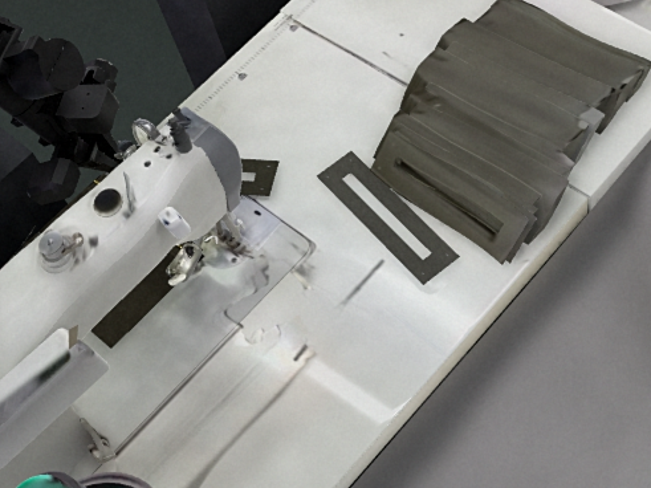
* **sensor-to-olive slotted strip at pixel column 261, row 178 distance:** 1.37 meters
* **range the spot at pixel column 218, row 161 to the olive slotted strip at pixel column 261, row 178:** 0.21 meters
* **the spot at pixel column 581, row 105 range from camera:** 1.30 meters
